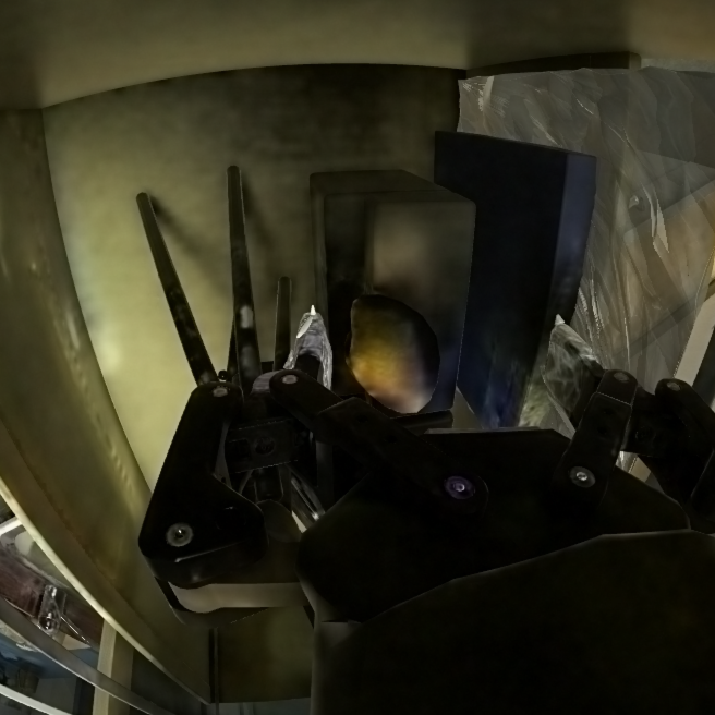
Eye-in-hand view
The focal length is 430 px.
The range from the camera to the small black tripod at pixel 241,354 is 179 mm.
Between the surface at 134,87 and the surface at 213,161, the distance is 82 mm.
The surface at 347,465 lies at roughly 100 mm from the camera.
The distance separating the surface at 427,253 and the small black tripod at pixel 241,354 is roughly 100 mm.
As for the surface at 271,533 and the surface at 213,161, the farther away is the surface at 213,161.
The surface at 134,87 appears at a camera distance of 227 mm.
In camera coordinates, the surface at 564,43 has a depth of 136 mm.
